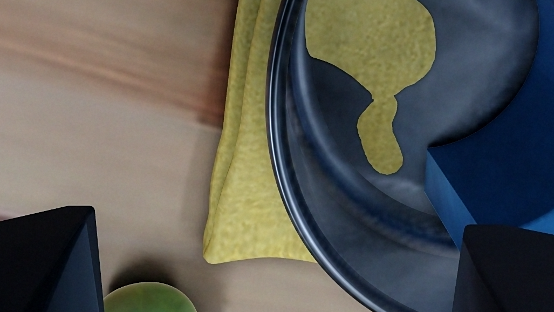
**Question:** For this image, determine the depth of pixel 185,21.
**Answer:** 5.3 inches.

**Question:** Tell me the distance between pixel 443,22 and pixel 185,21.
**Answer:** 1.8 inches.

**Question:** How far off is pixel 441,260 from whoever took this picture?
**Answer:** 5.7 inches.

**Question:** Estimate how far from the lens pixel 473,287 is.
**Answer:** 3.0 inches.

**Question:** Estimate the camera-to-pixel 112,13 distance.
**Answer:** 5.2 inches.

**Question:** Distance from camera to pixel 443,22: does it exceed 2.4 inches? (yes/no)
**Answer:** Yes.

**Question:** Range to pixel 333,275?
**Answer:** 4.6 inches.

